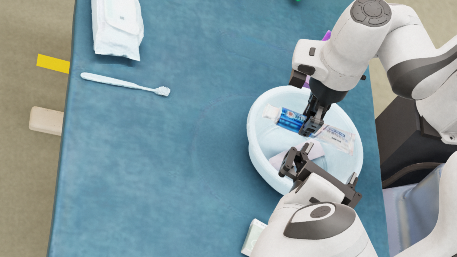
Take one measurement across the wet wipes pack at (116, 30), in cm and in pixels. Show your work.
Physical size ≈ 10.3 cm
Endpoints: (92, 30), (143, 30)
Size in the image = 143 - 92 = 51 px
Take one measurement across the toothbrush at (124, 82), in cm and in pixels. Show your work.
Physical size ≈ 18.3 cm
Endpoints: (81, 73), (169, 92)
Size in the image = √((169 - 81)² + (92 - 73)²) = 90 px
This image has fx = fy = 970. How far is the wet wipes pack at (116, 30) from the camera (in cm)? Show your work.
Distance = focal length · physical size / size in the image = 970 · 10.3 / 51 = 195.9 cm
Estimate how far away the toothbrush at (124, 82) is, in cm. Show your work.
Distance = focal length · physical size / size in the image = 970 · 18.3 / 90 = 197.2 cm
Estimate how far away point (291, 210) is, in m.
1.507
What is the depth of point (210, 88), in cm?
204.1
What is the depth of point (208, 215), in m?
1.872
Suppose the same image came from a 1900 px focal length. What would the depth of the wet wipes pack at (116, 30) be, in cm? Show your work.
Distance = focal length · physical size / size in the image = 1900 · 10.3 / 51 = 383.7 cm
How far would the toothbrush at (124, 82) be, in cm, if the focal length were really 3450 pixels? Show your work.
Distance = focal length · physical size / size in the image = 3450 · 18.3 / 90 = 701.5 cm
